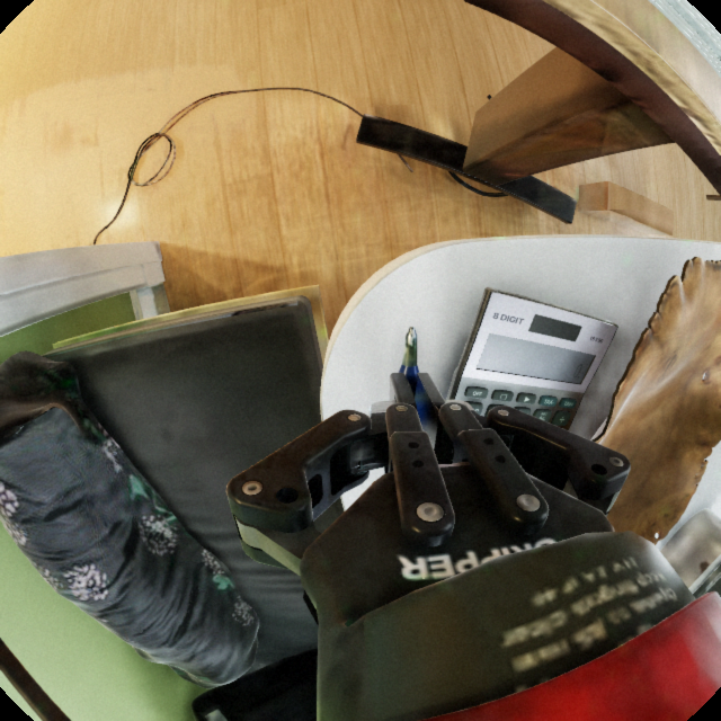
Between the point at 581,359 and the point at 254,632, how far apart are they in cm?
80.4

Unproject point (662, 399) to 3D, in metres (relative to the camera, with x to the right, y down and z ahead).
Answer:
(0.262, 0.034, 0.206)

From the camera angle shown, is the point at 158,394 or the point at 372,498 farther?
the point at 158,394

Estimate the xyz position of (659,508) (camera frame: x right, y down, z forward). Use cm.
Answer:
(30.7, 15.2, 22.2)

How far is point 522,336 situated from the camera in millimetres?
166

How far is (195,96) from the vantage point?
67.3 centimetres

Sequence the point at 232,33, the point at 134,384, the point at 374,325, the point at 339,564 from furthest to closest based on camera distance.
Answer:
the point at 232,33
the point at 134,384
the point at 374,325
the point at 339,564

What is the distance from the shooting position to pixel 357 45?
654 millimetres

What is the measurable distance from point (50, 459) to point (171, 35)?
1.208 metres

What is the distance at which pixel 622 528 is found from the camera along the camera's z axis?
230 mm

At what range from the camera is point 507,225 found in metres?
0.855

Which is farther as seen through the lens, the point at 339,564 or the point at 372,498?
the point at 372,498

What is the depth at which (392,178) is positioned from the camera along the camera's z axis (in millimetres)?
802

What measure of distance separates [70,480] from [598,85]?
2.697 feet

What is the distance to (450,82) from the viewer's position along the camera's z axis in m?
0.703

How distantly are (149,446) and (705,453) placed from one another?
2.327ft

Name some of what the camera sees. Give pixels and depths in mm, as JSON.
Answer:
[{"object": "dark floral cushion", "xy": [79, 473], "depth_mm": 320}, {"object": "blue pen", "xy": [411, 340], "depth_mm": 158}]

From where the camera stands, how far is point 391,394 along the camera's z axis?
0.525 ft
